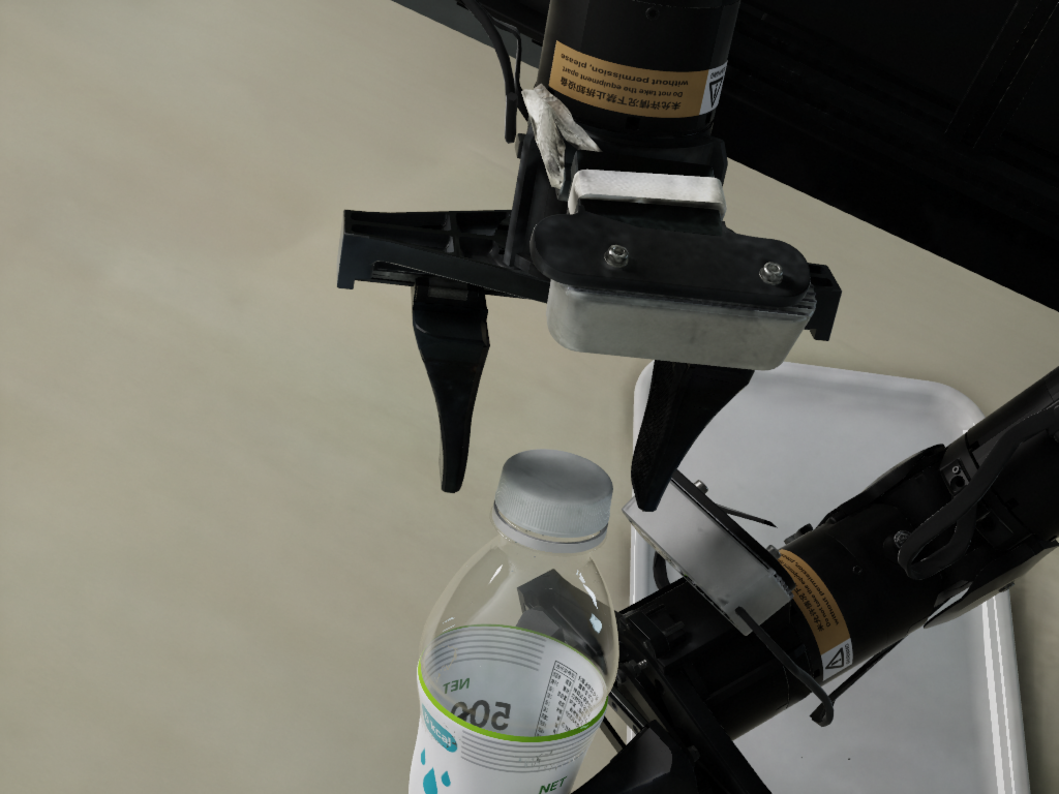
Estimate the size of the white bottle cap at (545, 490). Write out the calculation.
True span: about 3.9 cm
Endpoints: (499, 479), (610, 507)
Span in the image = sqrt((610 - 499)^2 + (507 - 479)^2) = 114 px
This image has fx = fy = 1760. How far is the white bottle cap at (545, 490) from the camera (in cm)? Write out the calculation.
Distance = focal length * true span / span in the image = 1760 * 3.9 / 114 = 60.2 cm
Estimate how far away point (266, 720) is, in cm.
80.9
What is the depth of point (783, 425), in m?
0.935
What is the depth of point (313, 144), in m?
0.987
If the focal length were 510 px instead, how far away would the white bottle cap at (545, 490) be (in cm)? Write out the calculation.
Distance = focal length * true span / span in the image = 510 * 3.9 / 114 = 17.4 cm
